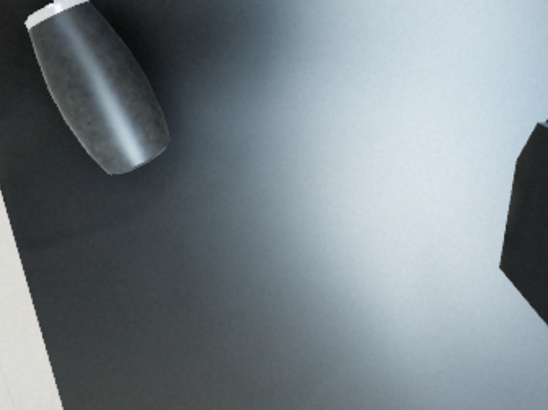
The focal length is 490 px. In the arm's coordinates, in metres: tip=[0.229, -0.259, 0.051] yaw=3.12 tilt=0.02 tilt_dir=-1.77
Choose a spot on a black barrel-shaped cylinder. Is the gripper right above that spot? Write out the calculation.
Black barrel-shaped cylinder: pixel (117, 111)
Going straight down, the gripper lands at: (244, 75)
Offset right in the picture: about -0.035 m
Offset up in the picture: about -0.007 m
Picture right, in the arm's axes = (cos(yaw), sin(yaw)) = (cos(3.12), sin(3.12)) = (-1.000, 0.022)
Picture up, in the arm's axes = (-sin(yaw), cos(yaw)) = (-0.022, -1.000)
Move = offset right * picture right + offset up * picture up = -0.035 * (-1.000, 0.022) + (-0.007) * (-0.022, -1.000) = (0.035, 0.006) m
New position = tip + move = (0.229, -0.259) + (0.035, 0.006) = (0.264, -0.253) m
Length of the move = sqrt(0.035^2 + 0.006^2) = 0.036 m
Lined up (within 0.02 m)? 0.036 >= 0.02, so no
